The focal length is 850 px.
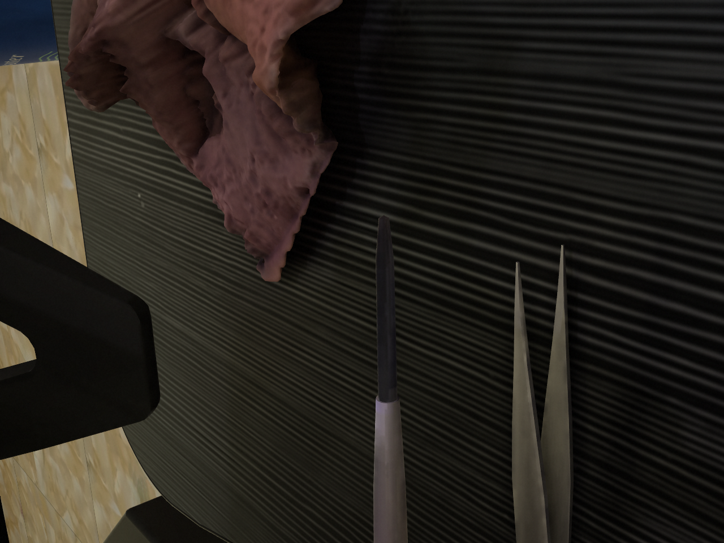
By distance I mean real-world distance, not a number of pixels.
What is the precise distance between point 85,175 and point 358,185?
0.619ft

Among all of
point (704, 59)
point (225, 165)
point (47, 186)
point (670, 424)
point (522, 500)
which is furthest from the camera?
point (47, 186)

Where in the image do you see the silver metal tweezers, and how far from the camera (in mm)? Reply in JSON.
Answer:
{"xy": [543, 522], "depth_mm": 170}

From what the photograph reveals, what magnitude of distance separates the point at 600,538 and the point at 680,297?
0.185 ft

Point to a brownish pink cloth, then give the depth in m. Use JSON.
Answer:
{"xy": [267, 125], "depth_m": 0.207}

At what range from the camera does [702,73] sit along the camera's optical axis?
0.132 meters

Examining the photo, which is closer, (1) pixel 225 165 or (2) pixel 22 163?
(1) pixel 225 165

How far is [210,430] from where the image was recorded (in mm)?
312

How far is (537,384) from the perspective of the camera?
6.89 inches

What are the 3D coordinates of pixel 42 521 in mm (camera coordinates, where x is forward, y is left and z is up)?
(1716, 644, -504)

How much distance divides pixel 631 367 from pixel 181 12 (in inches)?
6.06

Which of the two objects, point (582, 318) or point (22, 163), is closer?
point (582, 318)

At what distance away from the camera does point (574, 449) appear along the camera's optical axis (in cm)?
17.1

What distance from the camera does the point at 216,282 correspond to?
281mm

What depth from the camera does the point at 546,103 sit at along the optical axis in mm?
157

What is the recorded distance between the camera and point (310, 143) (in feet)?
0.664

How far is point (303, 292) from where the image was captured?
0.785ft

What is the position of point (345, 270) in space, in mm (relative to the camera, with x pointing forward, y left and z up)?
(221, 4, 0)
